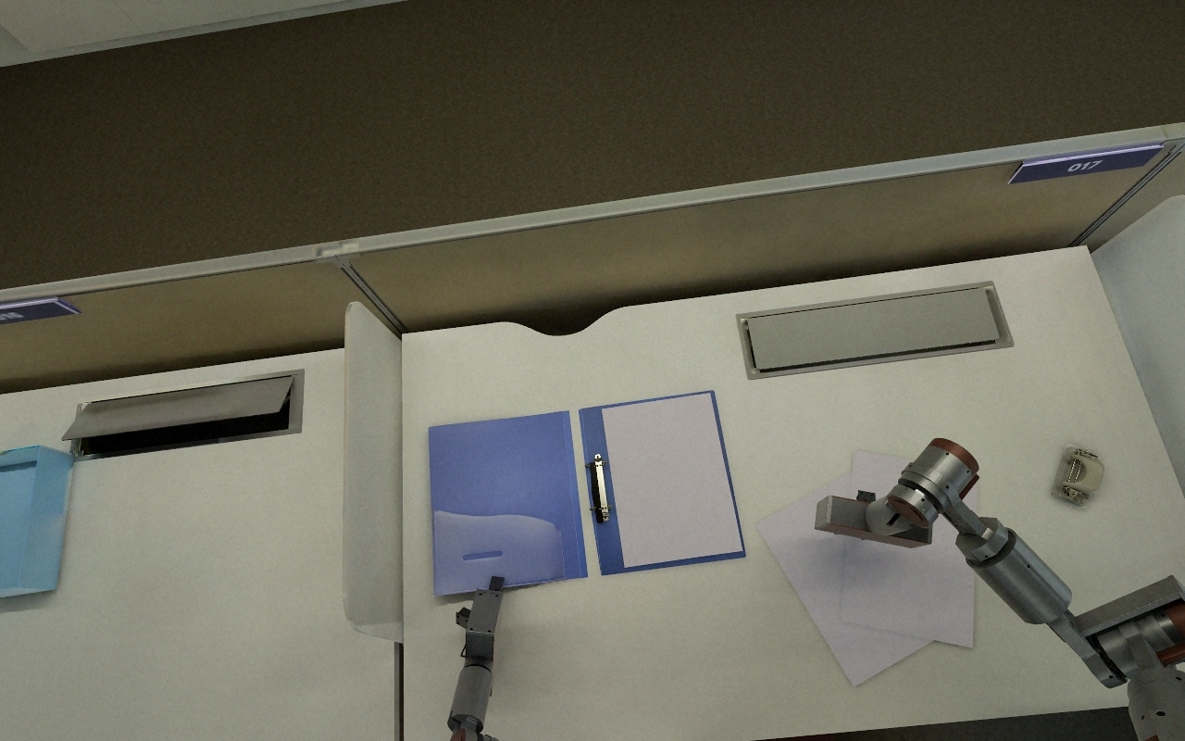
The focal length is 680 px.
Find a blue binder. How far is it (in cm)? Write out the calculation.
Position in the image: (505, 522)
Edges: (491, 419), (511, 587)
Size in pixels = √((511 − 491)² + (587 − 419)²) = 169 px
True size ≈ 31.3 cm
Depth = focal length × true size / size in pixels = 680 × 31.3 / 169 = 125.9 cm
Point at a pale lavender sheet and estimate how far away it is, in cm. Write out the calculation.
Position in the image: (667, 470)
Edges: (660, 400), (683, 559)
Size in pixels = √((683 − 660)² + (559 − 400)²) = 161 px
True size ≈ 29.6 cm
Depth = focal length × true size / size in pixels = 680 × 29.6 / 161 = 125.0 cm
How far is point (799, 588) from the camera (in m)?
1.168
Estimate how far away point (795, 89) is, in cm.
241.6
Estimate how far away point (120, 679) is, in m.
1.247
